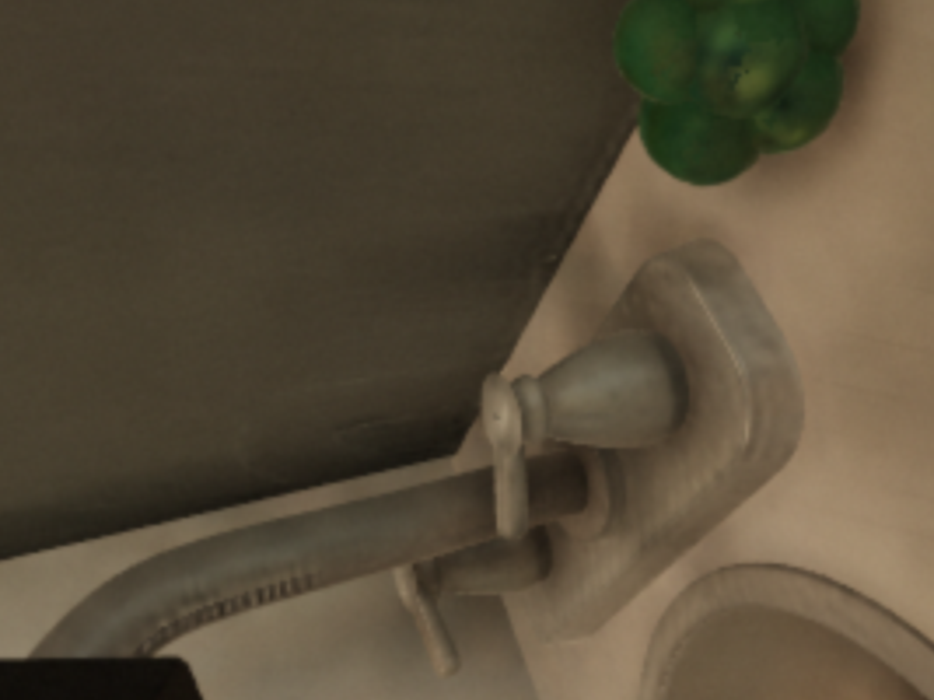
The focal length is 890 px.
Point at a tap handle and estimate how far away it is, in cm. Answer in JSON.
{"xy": [617, 372], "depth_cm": 20.1}
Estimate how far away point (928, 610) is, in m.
0.176
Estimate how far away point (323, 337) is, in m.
0.265
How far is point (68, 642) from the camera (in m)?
0.172
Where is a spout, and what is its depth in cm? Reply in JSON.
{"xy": [141, 614], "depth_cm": 18.0}
